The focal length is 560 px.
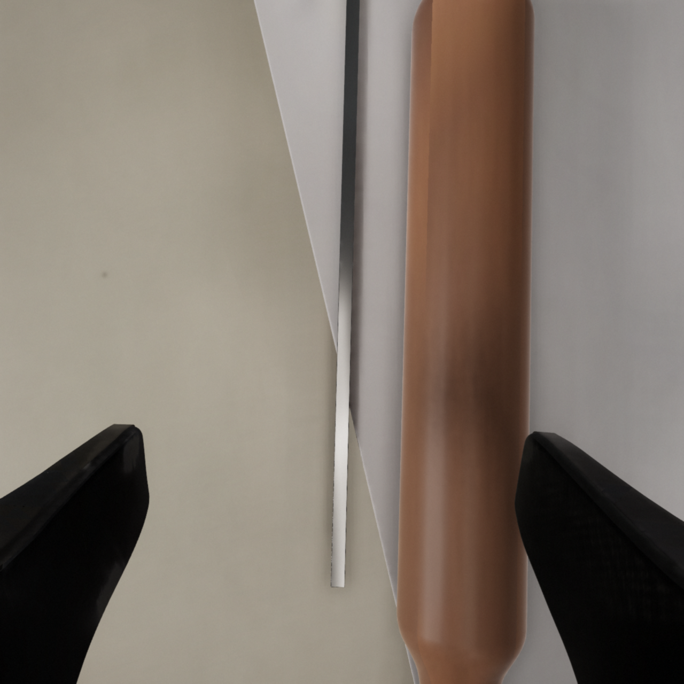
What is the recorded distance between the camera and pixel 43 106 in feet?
0.75

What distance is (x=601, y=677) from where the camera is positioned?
0.09m

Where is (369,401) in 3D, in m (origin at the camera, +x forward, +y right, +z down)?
(0.206, 0.010, 0.022)

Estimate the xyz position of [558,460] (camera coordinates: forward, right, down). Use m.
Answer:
(0.105, 0.040, 0.022)

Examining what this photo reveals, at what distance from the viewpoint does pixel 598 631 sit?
0.09 metres

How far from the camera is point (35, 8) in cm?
23.0

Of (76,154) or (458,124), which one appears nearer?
(458,124)

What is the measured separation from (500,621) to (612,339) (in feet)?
0.35

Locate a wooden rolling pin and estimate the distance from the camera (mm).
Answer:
(480,458), 164 mm

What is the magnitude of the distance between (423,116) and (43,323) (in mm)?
163

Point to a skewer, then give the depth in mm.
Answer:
(344, 276), 206 mm

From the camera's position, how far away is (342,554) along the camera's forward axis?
20.0cm

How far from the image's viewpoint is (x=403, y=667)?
0.706 ft

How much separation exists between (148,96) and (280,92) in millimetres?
58

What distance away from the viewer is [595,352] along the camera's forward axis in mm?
206

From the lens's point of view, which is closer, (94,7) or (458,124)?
(458,124)

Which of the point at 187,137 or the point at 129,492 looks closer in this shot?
the point at 129,492

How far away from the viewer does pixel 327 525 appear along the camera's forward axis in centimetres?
21.8

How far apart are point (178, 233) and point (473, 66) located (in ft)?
0.41
